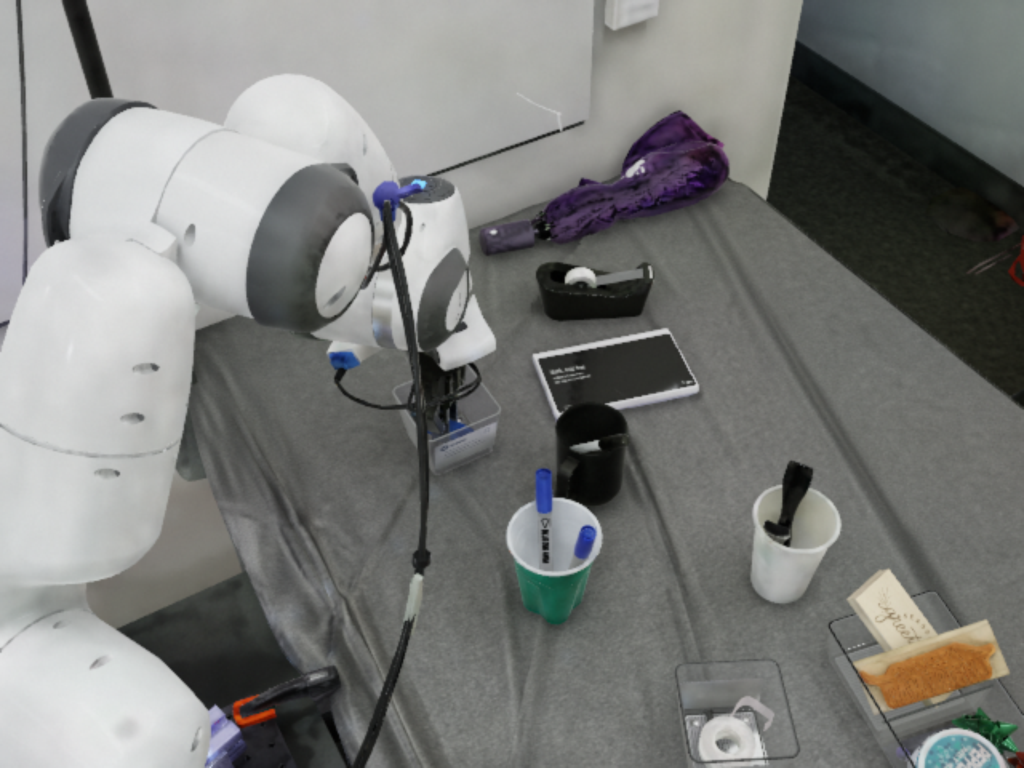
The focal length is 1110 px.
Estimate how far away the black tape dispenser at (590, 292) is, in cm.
150.4
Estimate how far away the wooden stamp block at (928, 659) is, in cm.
103.3
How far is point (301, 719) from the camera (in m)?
1.128
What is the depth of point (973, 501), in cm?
130.7
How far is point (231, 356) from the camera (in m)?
1.493
